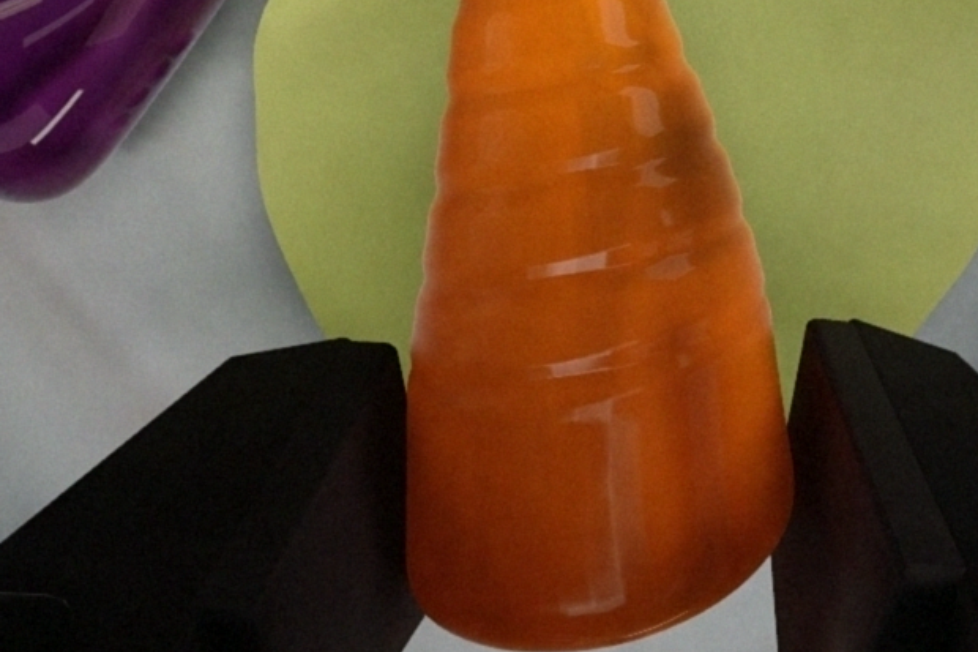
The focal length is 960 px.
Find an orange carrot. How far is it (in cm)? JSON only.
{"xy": [641, 496], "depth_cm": 6.2}
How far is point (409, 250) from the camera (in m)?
0.110
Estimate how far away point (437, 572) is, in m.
0.067
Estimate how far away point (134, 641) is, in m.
0.047
